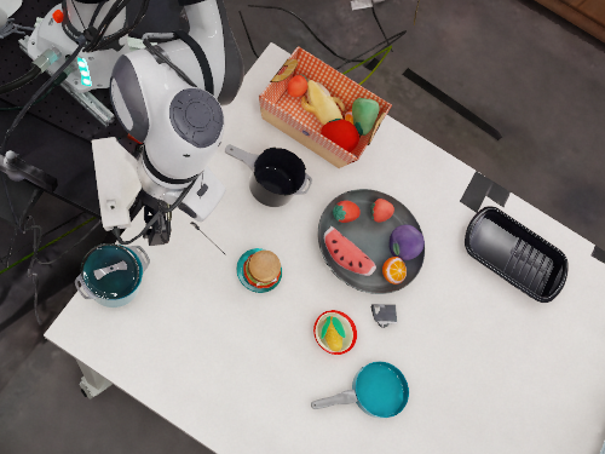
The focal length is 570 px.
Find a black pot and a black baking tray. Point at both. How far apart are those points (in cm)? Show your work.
Black pot: at (281, 168), depth ~ 132.4 cm
Black baking tray: at (529, 260), depth ~ 135.3 cm
Offset across the image ~ 62.8 cm
Depth offset = 135.3 - 132.4 = 2.9 cm
Total distance = sqrt(offset across the image**2 + depth offset**2) = sqrt(62.8**2 + 2.9**2) = 62.9 cm
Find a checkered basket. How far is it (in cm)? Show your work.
Pixel: (287, 104)
Edge pixels: (273, 76), (371, 140)
Span in pixels = sqrt((371 - 273)**2 + (140 - 76)**2) = 117 px
Real span ~ 26.2 cm
Distance from the camera = focal length * real span / span in pixels = 570 * 26.2 / 117 = 127.6 cm
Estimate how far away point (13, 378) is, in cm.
180.9
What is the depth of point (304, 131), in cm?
128.6
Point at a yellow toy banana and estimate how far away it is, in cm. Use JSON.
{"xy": [327, 114], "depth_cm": 134.0}
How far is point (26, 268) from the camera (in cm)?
193.3
